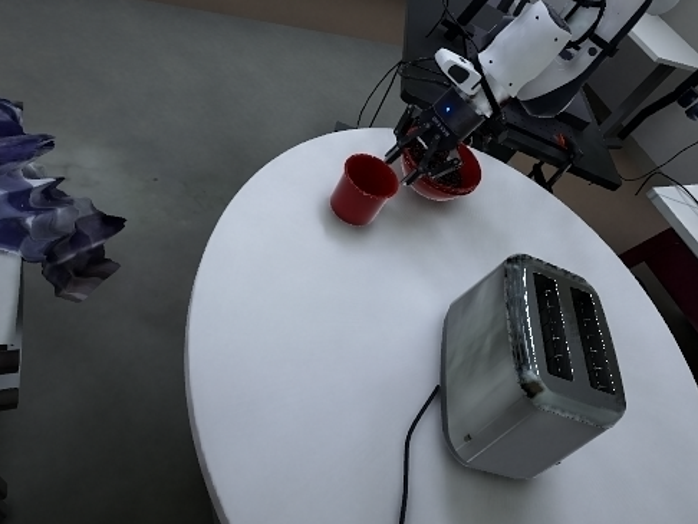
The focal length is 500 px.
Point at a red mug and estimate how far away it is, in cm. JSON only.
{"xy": [359, 200], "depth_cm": 76.4}
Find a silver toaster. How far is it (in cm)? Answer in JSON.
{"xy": [526, 398], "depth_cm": 53.7}
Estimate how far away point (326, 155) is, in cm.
88.5
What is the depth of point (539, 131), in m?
1.220
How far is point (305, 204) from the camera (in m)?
0.788
